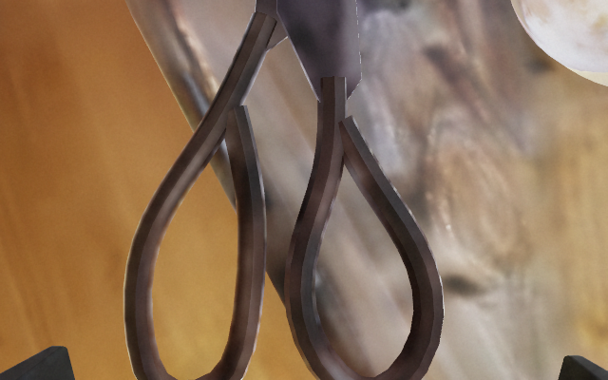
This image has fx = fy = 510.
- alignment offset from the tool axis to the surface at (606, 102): right 10.0 cm, up 3.1 cm
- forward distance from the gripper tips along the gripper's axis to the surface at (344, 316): 2.7 cm
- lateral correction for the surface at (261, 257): left
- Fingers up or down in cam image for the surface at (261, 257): up
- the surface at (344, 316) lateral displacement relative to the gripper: right 0.8 cm
